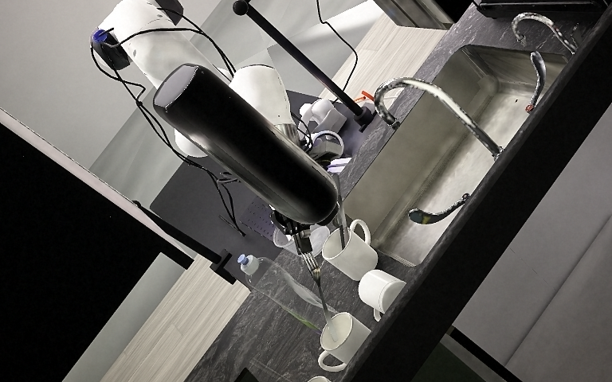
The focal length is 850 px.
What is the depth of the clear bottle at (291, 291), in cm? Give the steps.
Physical span ≈ 5.6 cm
Endpoints: (281, 307), (298, 282)
Span in pixels = sqrt((298 - 281)^2 + (307 - 282)^2) = 30 px
Distance = focal length * physical span / span in pixels = 850 * 5.6 / 30 = 158.7 cm
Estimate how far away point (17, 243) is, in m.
1.12
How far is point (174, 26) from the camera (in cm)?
169.0
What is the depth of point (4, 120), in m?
1.18
